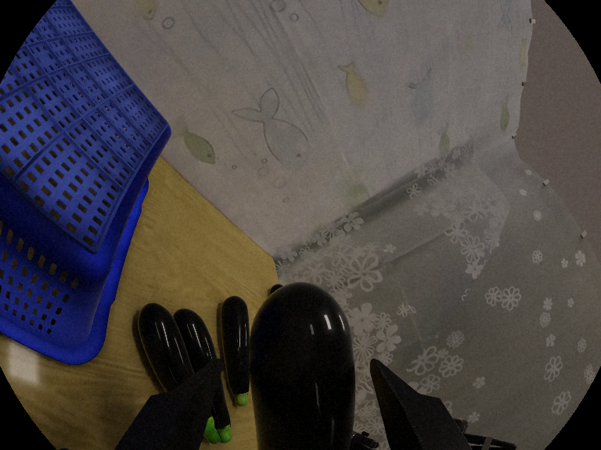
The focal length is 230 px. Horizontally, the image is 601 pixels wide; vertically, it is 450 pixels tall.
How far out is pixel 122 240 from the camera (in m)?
0.198

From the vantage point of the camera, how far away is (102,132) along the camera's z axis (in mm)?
109

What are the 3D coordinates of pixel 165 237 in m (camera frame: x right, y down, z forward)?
(-0.184, 0.017, 0.274)

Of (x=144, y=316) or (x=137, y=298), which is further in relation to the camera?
(x=137, y=298)

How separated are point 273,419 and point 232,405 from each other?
253 millimetres

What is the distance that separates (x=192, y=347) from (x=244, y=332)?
0.313 feet

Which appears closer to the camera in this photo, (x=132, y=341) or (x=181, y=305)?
(x=132, y=341)

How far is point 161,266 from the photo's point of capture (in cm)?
24.6

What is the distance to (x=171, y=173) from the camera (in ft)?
1.122

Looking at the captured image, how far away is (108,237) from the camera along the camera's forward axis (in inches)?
3.81

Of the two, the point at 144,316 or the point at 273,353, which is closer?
the point at 273,353

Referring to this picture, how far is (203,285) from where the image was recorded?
0.308m

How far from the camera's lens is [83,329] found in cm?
9.3

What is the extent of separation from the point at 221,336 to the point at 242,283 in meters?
0.141

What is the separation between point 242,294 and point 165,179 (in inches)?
9.47

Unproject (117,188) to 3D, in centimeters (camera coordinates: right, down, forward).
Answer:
(-11.9, -2.4, 11.4)

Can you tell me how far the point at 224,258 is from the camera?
1.291 ft
